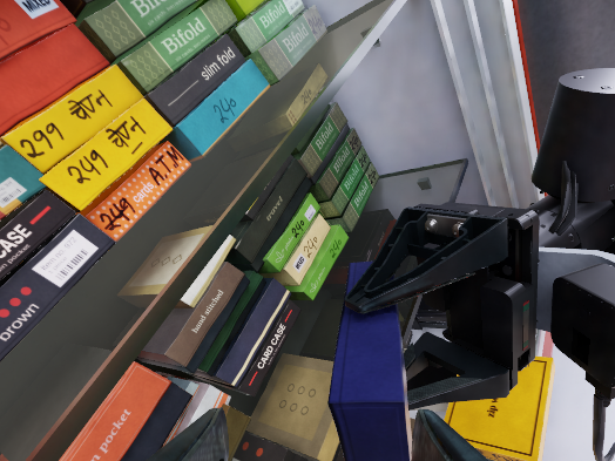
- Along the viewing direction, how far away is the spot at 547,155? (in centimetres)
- 23.1cm from the camera.
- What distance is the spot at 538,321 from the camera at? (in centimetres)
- 20.5cm.
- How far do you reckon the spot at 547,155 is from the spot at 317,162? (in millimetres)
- The distance is about 290mm.
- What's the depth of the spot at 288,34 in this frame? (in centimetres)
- 44.5cm, roughly.
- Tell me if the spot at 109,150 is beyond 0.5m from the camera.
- No
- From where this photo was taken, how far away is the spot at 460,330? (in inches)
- It's 9.1in away.
